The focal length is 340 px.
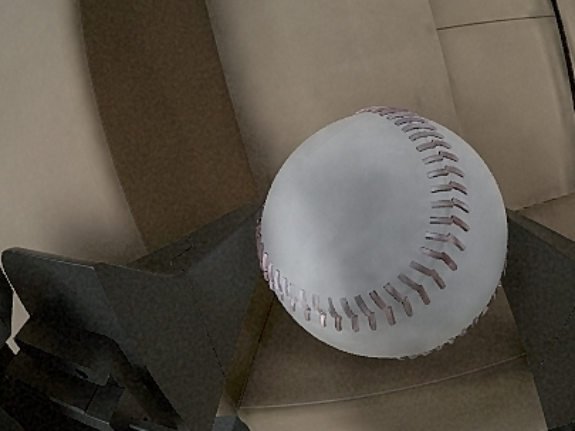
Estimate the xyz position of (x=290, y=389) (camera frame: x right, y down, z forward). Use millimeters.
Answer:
(-1, 57, 102)

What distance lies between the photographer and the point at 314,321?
0.08 meters

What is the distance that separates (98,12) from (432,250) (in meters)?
0.10

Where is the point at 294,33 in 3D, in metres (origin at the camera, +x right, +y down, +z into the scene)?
(0.001, -0.083, 0.140)

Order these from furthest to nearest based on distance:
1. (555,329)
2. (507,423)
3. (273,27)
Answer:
(273,27)
(507,423)
(555,329)

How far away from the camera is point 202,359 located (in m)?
0.07

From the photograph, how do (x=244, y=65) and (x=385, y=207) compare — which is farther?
(x=244, y=65)

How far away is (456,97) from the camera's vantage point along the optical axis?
14.1cm

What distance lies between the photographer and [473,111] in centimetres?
14.2

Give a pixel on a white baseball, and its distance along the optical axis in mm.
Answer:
[382, 193], 65 mm

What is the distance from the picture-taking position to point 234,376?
0.11 metres

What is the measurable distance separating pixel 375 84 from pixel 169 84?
8.9cm

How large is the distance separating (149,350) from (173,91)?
86 millimetres

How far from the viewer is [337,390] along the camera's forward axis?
9.6 centimetres

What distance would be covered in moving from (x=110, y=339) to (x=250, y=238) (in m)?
0.05

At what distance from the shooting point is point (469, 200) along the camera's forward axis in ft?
0.21

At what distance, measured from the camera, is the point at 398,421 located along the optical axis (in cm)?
8.7

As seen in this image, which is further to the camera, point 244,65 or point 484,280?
point 244,65
